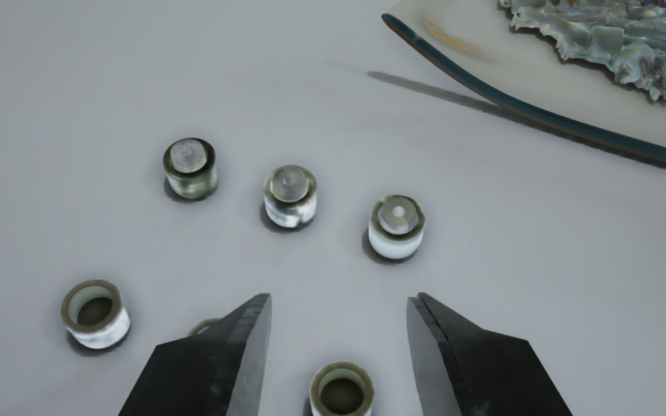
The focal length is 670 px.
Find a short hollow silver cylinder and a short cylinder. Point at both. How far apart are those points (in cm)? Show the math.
Short hollow silver cylinder: at (98, 302), depth ≈ 17.2 cm
Short cylinder: at (290, 178), depth ≈ 18.4 cm
Difference across the image ≈ 5.8 cm
Depth difference = 18.4 - 17.2 = 1.2 cm
Distance = √(difference across the image² + depth difference²) = √(5.8² + 1.2²) = 5.9 cm
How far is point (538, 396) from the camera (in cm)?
7.8
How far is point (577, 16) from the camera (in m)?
0.228
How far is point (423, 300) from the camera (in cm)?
11.7
